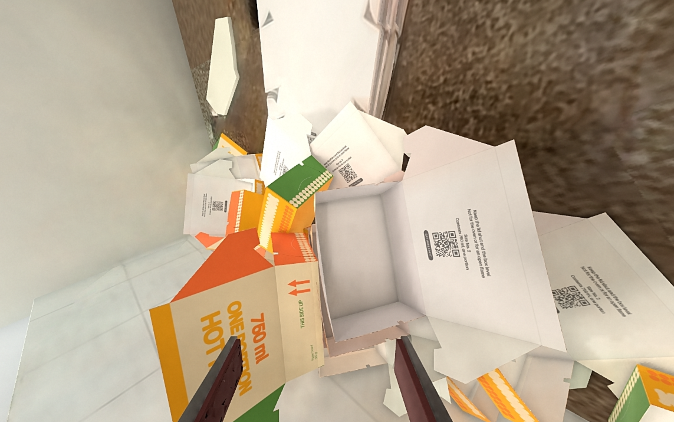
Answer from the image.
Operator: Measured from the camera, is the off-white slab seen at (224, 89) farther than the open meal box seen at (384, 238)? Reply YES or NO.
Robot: YES
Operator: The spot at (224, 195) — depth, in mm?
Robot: about 664 millimetres
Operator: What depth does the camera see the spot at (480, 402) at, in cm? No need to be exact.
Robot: about 35 centimetres
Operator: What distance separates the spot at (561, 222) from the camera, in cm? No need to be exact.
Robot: about 29 centimetres
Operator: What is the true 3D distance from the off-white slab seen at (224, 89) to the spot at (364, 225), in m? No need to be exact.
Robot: about 0.63 metres
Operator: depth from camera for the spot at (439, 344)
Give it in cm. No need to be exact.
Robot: about 28 centimetres
